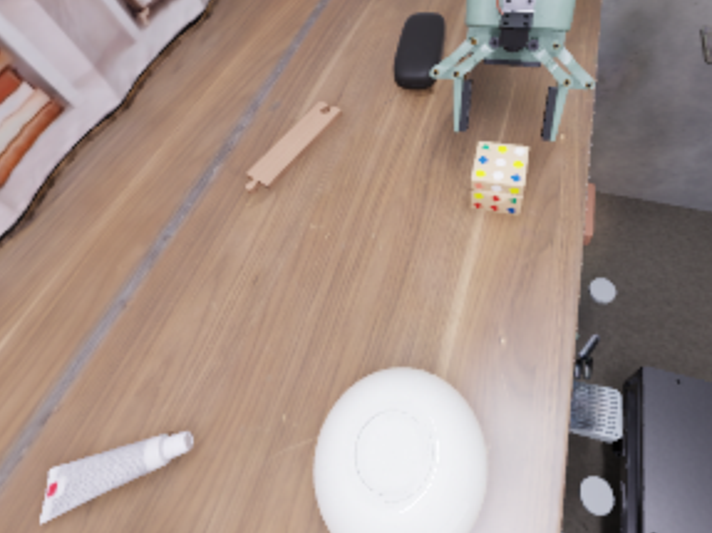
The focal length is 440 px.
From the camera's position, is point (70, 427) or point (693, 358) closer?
point (70, 427)

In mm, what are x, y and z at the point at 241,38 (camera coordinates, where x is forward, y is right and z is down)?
(730, -189, -400)

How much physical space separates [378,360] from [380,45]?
49.1cm

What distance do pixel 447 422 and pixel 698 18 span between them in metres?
1.065

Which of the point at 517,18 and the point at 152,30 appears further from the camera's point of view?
the point at 152,30

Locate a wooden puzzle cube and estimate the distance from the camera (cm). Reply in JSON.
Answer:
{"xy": [502, 189], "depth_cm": 43.7}

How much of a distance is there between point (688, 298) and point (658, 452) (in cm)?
66.2

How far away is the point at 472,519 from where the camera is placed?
35.3 cm

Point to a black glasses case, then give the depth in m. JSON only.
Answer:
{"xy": [418, 48], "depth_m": 0.569}

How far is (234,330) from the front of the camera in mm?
487

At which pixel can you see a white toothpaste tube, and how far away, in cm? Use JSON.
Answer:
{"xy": [70, 494], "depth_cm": 43.9}

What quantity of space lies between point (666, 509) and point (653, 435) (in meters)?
0.107

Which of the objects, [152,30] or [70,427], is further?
[152,30]

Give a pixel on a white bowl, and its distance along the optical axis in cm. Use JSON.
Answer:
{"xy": [393, 511], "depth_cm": 33.1}

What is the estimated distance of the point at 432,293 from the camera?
455 mm

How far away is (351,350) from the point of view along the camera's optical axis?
17.71 inches

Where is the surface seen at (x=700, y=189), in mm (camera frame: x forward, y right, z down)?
(1216, 1098, -244)

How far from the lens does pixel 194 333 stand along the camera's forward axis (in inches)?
19.52

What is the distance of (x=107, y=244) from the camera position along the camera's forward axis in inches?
22.63

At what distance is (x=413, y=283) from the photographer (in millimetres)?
465

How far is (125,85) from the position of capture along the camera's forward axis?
2.208 ft
